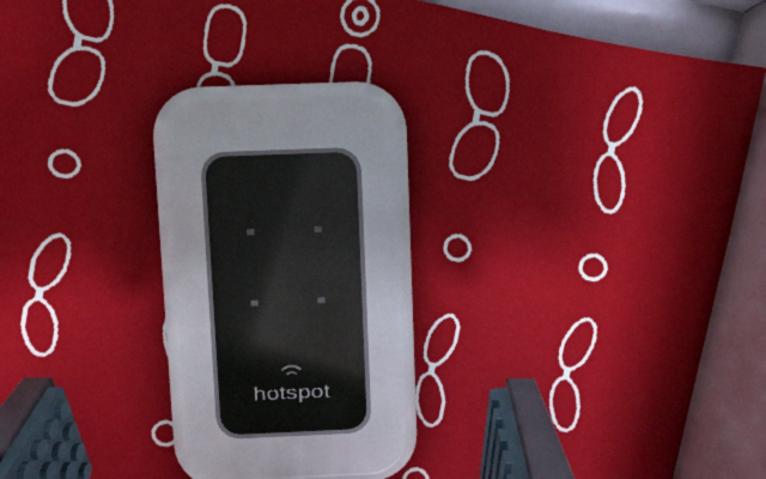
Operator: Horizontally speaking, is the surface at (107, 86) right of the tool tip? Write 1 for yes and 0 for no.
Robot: 0
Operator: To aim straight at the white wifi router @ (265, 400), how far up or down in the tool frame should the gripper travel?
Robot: In the wrist camera image, the vertical offset of the white wifi router @ (265, 400) from the gripper's pointing line is 1.8 centimetres down.
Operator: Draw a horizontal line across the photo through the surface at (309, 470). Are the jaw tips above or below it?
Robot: The jaw tips appear above the surface at (309, 470) in the photo.
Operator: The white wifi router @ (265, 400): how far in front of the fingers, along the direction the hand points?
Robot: The forward distance from the fingertips along the gripper's pointing direction to the white wifi router @ (265, 400) is 1.8 centimetres.
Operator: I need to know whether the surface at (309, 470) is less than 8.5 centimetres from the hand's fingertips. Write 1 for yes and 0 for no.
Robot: 1
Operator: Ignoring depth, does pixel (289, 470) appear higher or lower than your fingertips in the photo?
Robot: In the photo, pixel (289, 470) appears lower than the fingertips.
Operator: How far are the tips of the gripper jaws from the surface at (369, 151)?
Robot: The gap from the gripper tips to the surface at (369, 151) is around 5.6 centimetres.
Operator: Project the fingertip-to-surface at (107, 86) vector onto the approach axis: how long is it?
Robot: In the pointing direction, the distance still to close between the jaws and the surface at (107, 86) is 6.1 centimetres.
